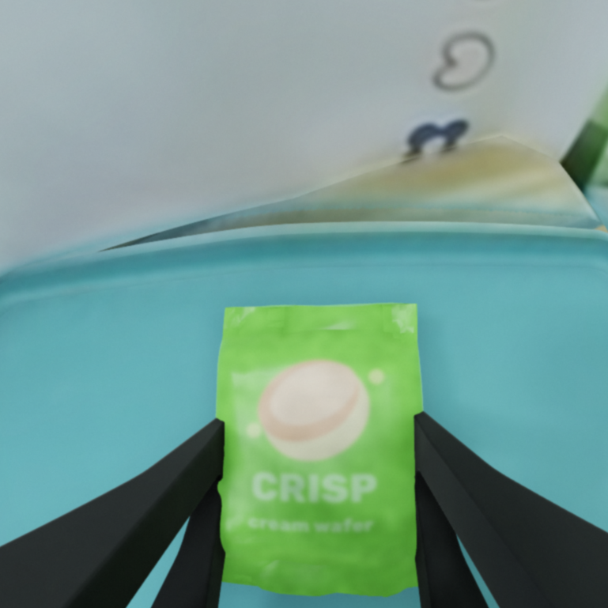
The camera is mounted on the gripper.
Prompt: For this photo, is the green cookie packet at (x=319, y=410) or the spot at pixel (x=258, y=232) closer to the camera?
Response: Of the green cookie packet at (x=319, y=410) and the spot at pixel (x=258, y=232), the one in front from the camera's view is the green cookie packet at (x=319, y=410).

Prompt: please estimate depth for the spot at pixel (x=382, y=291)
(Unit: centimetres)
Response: The camera sees the spot at pixel (x=382, y=291) at a depth of 12.2 centimeters.

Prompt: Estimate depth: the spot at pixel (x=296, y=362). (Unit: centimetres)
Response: Relative to the camera, the spot at pixel (x=296, y=362) sits at a depth of 8.5 centimeters.

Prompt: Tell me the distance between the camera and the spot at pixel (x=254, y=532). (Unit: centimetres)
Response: The distance from the camera to the spot at pixel (x=254, y=532) is 7.4 centimeters.

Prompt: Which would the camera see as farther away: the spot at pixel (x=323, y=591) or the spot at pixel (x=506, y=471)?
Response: Between the spot at pixel (x=323, y=591) and the spot at pixel (x=506, y=471), the more distant from the lens is the spot at pixel (x=506, y=471).

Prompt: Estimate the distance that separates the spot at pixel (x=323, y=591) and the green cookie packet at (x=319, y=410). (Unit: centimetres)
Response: The direct distance between the spot at pixel (x=323, y=591) and the green cookie packet at (x=319, y=410) works out to 4.5 centimeters.

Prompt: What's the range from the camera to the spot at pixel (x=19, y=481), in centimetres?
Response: In this image, the depth of the spot at pixel (x=19, y=481) is roughly 11.1 centimeters.

